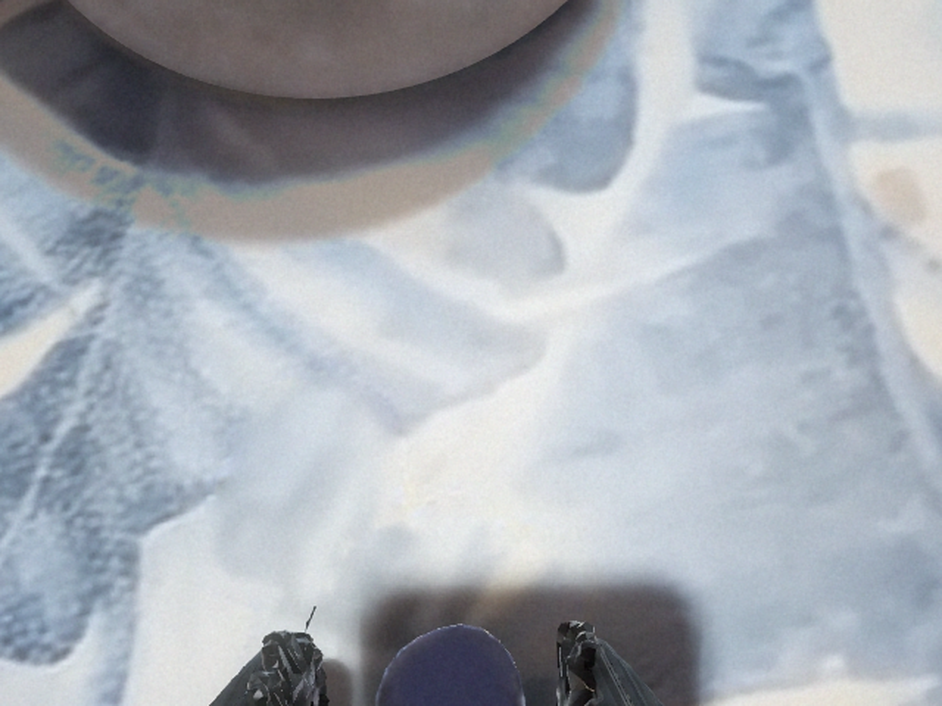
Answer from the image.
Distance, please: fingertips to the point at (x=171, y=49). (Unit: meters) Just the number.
0.090
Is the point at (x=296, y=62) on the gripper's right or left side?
left
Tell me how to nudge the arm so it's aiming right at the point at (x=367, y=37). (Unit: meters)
left by 0.008 and up by 0.054
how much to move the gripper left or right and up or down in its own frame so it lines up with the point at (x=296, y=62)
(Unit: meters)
left by 0.018 and up by 0.050
